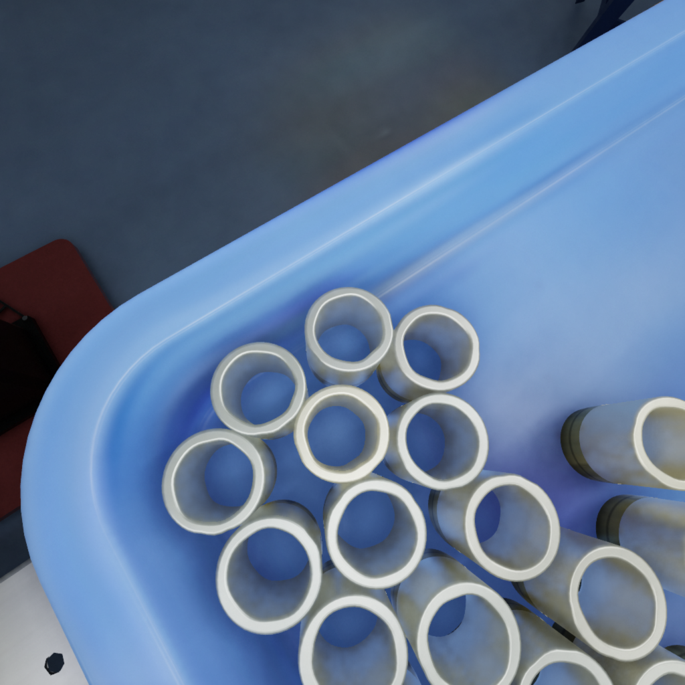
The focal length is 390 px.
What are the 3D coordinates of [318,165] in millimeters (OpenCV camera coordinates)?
(-61, -457, 1004)

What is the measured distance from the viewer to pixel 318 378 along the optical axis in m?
0.122

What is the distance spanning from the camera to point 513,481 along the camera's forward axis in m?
0.093

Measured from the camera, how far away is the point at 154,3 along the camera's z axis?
3.647 ft

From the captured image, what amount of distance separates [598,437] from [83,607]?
0.130 metres

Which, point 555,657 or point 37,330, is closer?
point 555,657

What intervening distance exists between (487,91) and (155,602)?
1.359m

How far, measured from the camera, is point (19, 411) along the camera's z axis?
751 millimetres

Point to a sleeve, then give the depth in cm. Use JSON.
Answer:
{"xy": [465, 447], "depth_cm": 10.2}

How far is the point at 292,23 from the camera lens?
3.698 feet

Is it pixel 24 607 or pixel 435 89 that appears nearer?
pixel 24 607

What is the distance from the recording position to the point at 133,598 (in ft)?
0.258

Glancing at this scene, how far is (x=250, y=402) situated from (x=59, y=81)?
134.3 cm

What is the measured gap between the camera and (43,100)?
100.1 centimetres

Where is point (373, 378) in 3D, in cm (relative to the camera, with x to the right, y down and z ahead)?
(1.0, 1.2, 12.8)

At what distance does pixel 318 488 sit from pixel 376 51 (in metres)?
1.338

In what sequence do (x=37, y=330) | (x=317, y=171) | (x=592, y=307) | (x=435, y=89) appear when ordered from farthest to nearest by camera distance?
(x=435, y=89), (x=317, y=171), (x=37, y=330), (x=592, y=307)

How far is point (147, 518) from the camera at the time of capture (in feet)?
0.306
